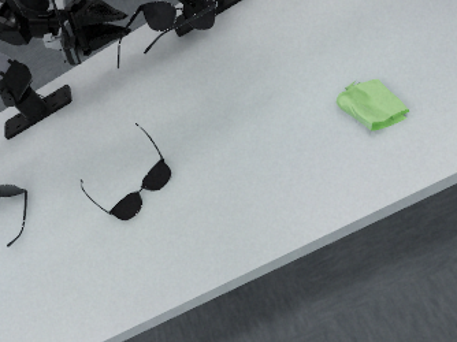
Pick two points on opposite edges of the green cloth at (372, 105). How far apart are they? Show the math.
Physical size ≈ 7.4 cm
Edge pixels: (358, 121), (388, 89)
Size in the image = √((388 − 358)² + (121 − 89)²) = 44 px
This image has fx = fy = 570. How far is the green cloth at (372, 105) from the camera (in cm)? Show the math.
Depth = focal length × physical size ÷ size in the image = 570 × 7.4 ÷ 44 = 95.9 cm
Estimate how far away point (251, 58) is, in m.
1.159
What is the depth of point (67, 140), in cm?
130.6
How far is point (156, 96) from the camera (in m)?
1.239
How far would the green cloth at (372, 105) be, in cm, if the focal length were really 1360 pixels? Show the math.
Depth = focal length × physical size ÷ size in the image = 1360 × 7.4 ÷ 44 = 228.7 cm
